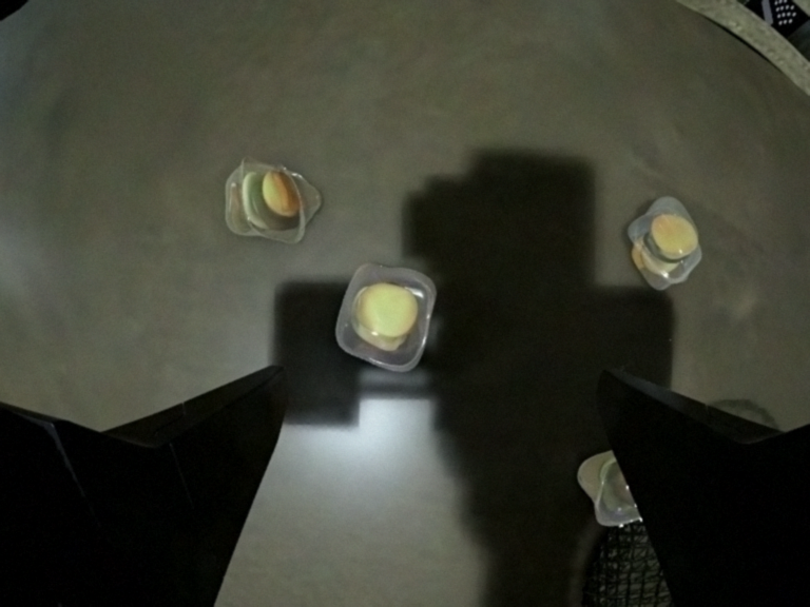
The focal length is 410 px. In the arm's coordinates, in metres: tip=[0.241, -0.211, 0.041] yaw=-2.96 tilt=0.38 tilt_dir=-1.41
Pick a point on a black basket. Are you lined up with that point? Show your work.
Black basket: pixel (591, 581)
Where the gripper would land: (431, 364)
Error right in the image ≈ 0.090 m
Error up in the image ≈ -0.120 m
Image right, in the arm's axes = (cos(yaw), sin(yaw)) = (cos(-2.96), sin(-2.96)) = (-0.984, -0.181)
Image up, in the arm's axes = (-sin(yaw), cos(yaw)) = (0.181, -0.984)
Move = error right · image right + error up · image up = 0.090 · (-0.984, -0.181) + (-0.120) · (0.181, -0.984) = (-0.110, 0.102) m
New position = tip + move = (0.241, -0.211) + (-0.110, 0.102) = (0.131, -0.109) m
Distance to move = √((-0.110)² + 0.102²) = 0.150 m
Lined up (within 0.02 m)? 0.150 ≥ 0.02, so no
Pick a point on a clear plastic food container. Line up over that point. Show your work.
Clear plastic food container: pixel (392, 310)
Where the gripper would land: (431, 364)
Error right in the image ≈ -0.017 m
Error up in the image ≈ 0.023 m
Image right, in the arm's axes = (cos(yaw), sin(yaw)) = (cos(-2.96), sin(-2.96)) = (-0.984, -0.181)
Image up, in the arm's axes = (-sin(yaw), cos(yaw)) = (0.181, -0.984)
Move = error right · image right + error up · image up = -0.017 · (-0.984, -0.181) + 0.023 · (0.181, -0.984) = (0.021, -0.020) m
New position = tip + move = (0.241, -0.211) + (0.021, -0.020) = (0.262, -0.231) m
Distance to move = √(0.021² + (-0.020)²) = 0.029 m
Already lined up (within 0.02 m)? 0.029 ≥ 0.02, so no
